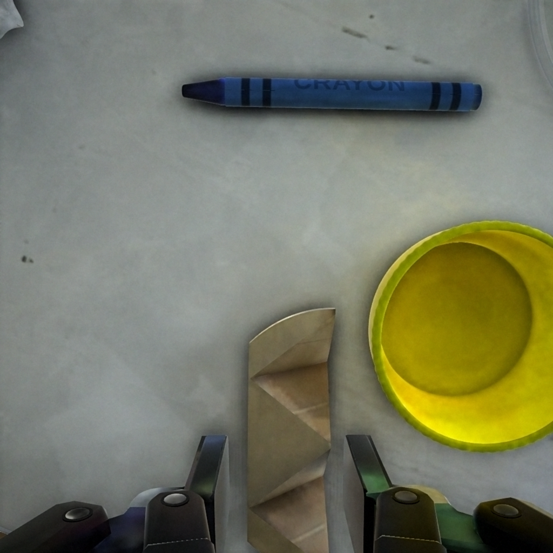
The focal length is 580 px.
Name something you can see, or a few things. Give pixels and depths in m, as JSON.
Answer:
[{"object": "blue crayon", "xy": [323, 89], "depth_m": 0.162}, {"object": "clear plastic cup", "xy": [536, 29], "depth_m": 0.165}, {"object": "tan faceted block", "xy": [292, 377], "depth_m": 0.162}]

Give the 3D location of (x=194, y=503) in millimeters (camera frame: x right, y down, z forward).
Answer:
(-17, 46, 117)

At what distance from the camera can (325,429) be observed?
157 mm

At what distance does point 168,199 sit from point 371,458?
0.307 feet

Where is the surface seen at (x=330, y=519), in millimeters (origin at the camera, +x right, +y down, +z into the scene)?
(17, 77, 183)

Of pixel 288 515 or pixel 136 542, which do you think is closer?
pixel 136 542

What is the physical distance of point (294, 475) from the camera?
0.156 meters

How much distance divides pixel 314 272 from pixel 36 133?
0.305 feet

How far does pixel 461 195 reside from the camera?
0.569 ft

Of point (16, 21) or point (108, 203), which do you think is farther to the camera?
point (108, 203)

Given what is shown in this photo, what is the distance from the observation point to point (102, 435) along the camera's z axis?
180 mm

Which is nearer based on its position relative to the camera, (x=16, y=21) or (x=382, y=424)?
(x=16, y=21)

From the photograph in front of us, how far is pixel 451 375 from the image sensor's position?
174 mm

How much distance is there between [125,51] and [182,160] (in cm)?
3.5

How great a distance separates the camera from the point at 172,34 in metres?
0.169

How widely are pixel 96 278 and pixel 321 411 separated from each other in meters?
0.078

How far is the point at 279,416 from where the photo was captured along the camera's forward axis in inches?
6.07

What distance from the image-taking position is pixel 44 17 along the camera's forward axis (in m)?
0.168
